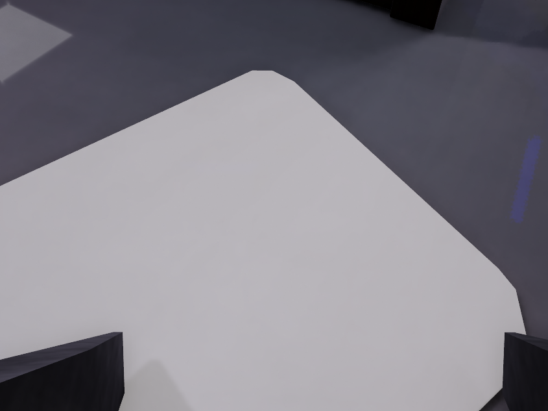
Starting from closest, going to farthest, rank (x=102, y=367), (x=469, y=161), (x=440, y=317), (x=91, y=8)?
(x=102, y=367)
(x=440, y=317)
(x=469, y=161)
(x=91, y=8)

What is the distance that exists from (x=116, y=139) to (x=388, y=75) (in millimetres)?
71

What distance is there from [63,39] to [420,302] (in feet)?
0.37

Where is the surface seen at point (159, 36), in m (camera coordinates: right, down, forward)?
(-0.030, -0.045, 0.161)

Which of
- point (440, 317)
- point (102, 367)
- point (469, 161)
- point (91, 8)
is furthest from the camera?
point (91, 8)

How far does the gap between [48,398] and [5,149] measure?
77mm

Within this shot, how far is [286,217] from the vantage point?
0.12 meters

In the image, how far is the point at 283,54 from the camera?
158 millimetres

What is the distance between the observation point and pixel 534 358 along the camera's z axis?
82 mm

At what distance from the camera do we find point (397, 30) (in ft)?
0.55

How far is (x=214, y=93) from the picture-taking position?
144 millimetres

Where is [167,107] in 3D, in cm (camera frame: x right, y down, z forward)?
(-2.5, -2.3, 14.3)

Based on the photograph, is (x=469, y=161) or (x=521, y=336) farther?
(x=469, y=161)

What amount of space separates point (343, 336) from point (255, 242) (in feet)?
0.08

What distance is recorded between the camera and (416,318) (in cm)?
10.8

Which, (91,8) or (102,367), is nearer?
(102,367)

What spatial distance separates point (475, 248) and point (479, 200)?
0.050 feet

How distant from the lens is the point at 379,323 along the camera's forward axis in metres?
0.11

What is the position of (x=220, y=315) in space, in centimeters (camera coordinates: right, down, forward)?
(-0.9, 1.9, 10.7)

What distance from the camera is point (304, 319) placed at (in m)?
0.11

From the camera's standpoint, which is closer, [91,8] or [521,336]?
[521,336]

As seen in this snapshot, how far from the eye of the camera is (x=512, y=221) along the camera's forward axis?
126mm

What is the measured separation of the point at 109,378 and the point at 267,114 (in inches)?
2.84
